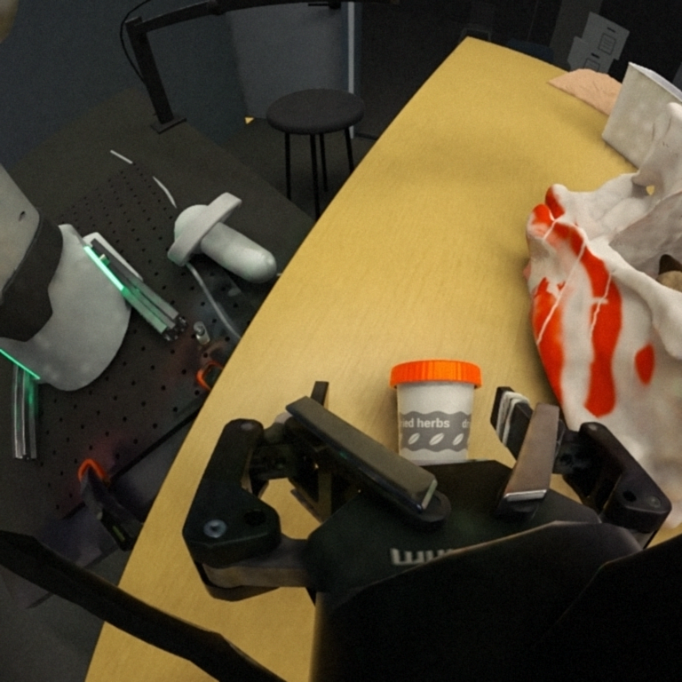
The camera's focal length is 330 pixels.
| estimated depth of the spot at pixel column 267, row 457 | 11 cm |
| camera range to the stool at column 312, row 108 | 106 cm |
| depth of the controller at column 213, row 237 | 29 cm |
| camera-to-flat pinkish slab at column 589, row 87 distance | 48 cm |
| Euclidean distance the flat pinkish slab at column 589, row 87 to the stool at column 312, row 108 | 96 cm |
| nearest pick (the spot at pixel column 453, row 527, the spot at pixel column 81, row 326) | the spot at pixel column 453, row 527 |
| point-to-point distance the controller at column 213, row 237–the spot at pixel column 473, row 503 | 30 cm |
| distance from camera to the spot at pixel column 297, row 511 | 17 cm |
